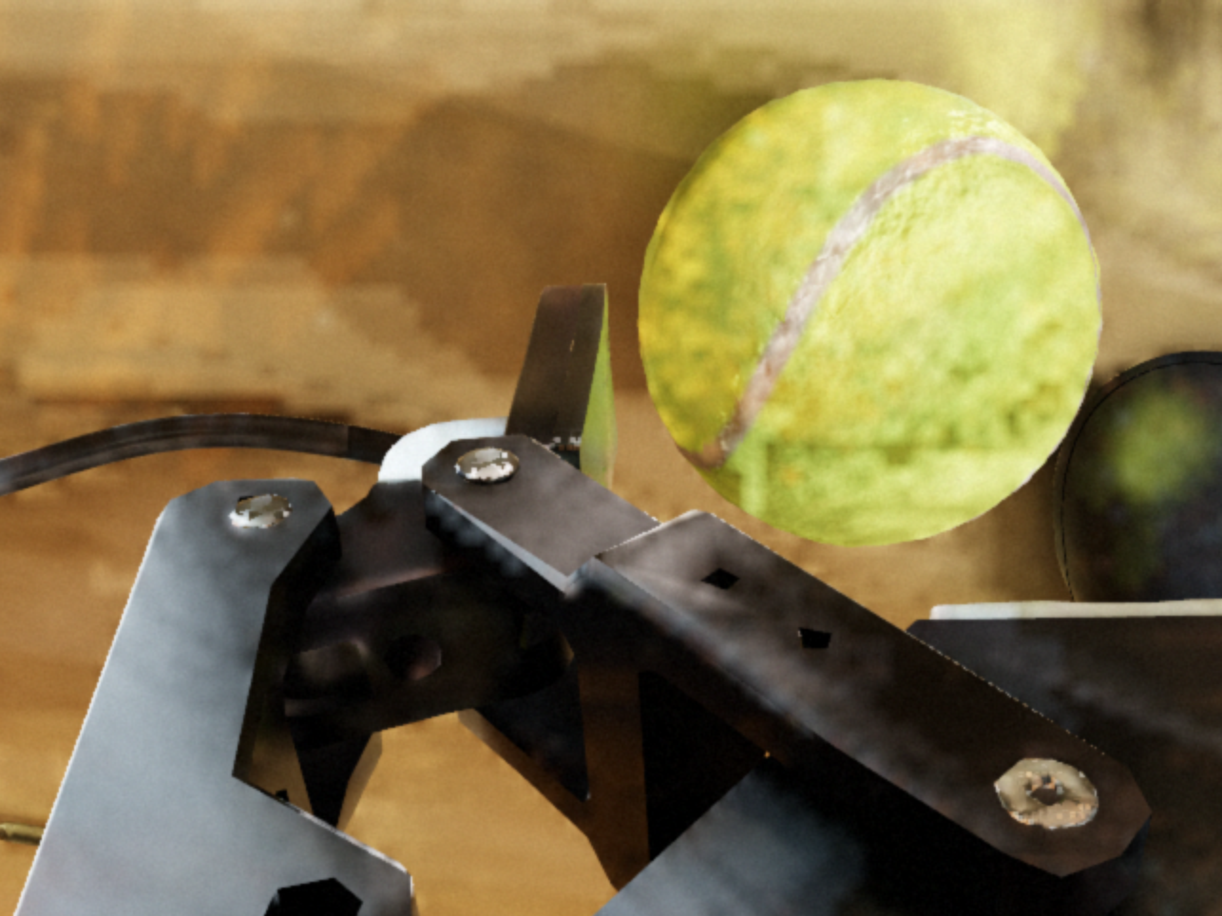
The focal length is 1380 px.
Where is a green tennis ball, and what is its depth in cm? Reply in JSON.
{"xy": [846, 350], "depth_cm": 16.2}
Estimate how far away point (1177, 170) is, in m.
0.212
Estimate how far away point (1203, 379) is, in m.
0.232
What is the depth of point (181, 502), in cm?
11.3
